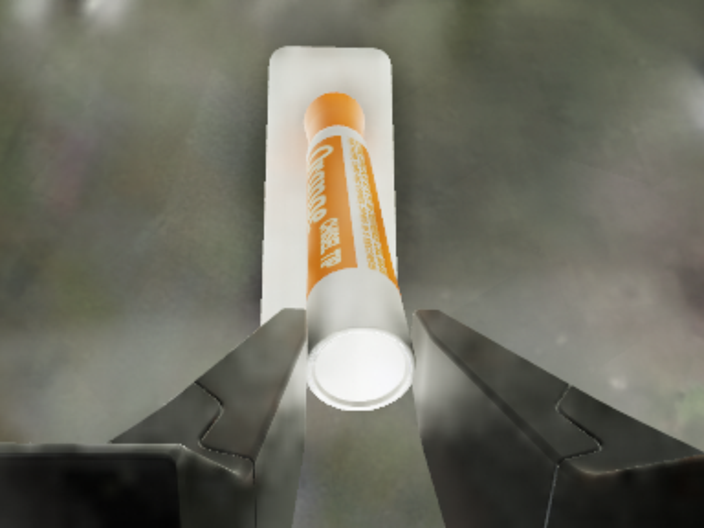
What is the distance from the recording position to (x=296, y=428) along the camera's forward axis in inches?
3.46

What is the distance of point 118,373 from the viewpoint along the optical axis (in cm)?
20.2

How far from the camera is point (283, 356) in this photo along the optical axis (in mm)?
84

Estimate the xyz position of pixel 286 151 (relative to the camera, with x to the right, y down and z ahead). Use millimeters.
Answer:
(-20, -34, 202)

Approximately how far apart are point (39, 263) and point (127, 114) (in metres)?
0.059

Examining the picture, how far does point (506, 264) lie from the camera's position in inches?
8.69

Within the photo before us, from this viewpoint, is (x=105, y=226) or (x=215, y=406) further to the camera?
(x=105, y=226)

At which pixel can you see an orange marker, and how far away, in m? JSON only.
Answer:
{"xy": [349, 338], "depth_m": 0.104}

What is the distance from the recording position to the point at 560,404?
73 millimetres

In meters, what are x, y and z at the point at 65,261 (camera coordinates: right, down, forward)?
(-0.092, -0.001, 0.210)

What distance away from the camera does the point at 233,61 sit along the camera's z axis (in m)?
0.235

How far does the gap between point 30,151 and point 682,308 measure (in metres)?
0.221

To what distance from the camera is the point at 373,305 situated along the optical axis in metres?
0.107

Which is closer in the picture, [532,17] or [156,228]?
[156,228]

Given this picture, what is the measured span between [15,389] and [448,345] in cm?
16.0

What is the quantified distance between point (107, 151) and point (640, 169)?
18.2cm

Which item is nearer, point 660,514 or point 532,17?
point 660,514

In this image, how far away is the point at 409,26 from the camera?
0.244 meters
